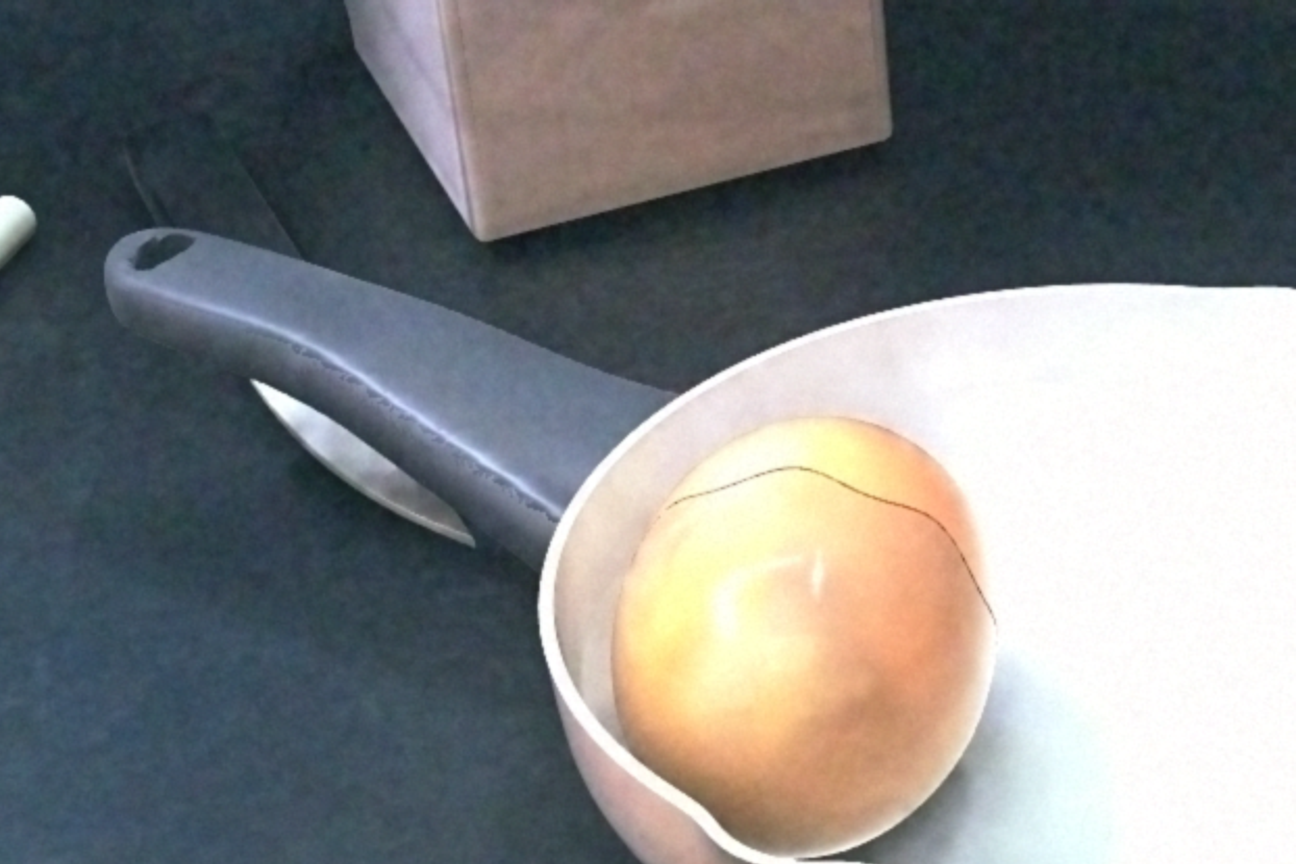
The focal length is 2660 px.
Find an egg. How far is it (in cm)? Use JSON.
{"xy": [840, 629], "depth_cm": 27.3}
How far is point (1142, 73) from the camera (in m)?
0.460
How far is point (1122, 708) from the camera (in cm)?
31.3
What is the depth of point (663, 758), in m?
0.281
